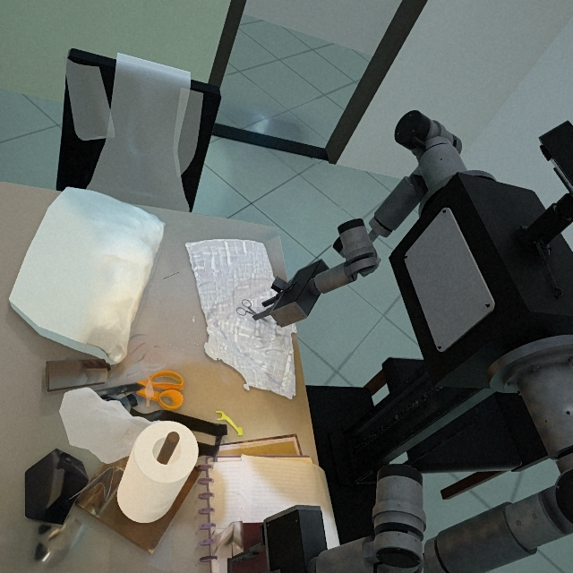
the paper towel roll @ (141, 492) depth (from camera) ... 0.735 metres
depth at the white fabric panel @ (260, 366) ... 1.118 metres
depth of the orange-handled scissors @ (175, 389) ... 1.006 metres
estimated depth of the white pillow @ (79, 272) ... 1.005 metres
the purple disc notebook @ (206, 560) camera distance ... 0.840 metres
